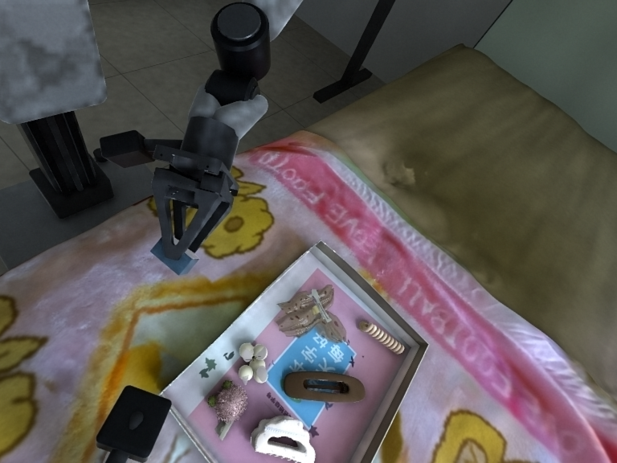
Along the viewing direction, how far away is point (x=586, y=442)? (Unit: inches) Point (x=586, y=442) sits 20.0 inches from the camera.
How far away from the viewer does the pink fluffy hair clip seen at (x=228, y=408) sit? (Unit: inches) From where the picture was taken, the pink fluffy hair clip seen at (x=228, y=408) is about 13.3 inches away.
Could you work out the distance between the pink fluffy hair clip seen at (x=228, y=408) and the small blue box seen at (x=190, y=257)? (Unit: inches) The Euclidean distance from the pink fluffy hair clip seen at (x=228, y=408) to the small blue box seen at (x=190, y=257) measures 7.4 inches.
